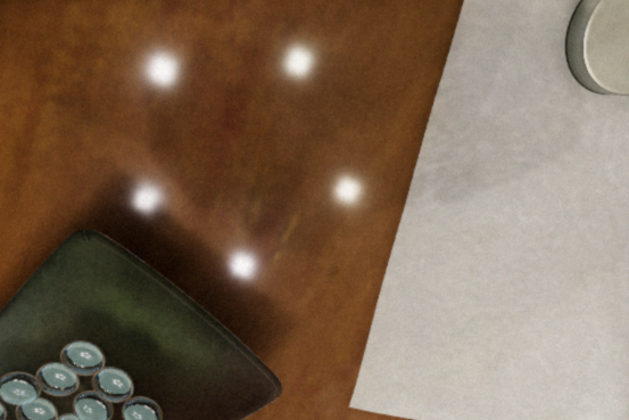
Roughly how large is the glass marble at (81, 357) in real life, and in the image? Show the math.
Actual size ≈ 1.8 cm
Edge pixels: (60, 357), (105, 357)
Apparent size = 105 − 60 = 45 px
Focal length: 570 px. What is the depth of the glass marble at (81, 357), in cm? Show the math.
Depth = focal length × actual size / apparent size = 570 × 1.8 / 45 = 22.8 cm
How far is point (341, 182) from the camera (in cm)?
22.8
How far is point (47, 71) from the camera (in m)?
0.207
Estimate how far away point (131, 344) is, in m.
0.232
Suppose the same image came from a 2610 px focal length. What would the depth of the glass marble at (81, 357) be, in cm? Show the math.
Depth = focal length × actual size / apparent size = 2610 × 1.8 / 45 = 104.4 cm
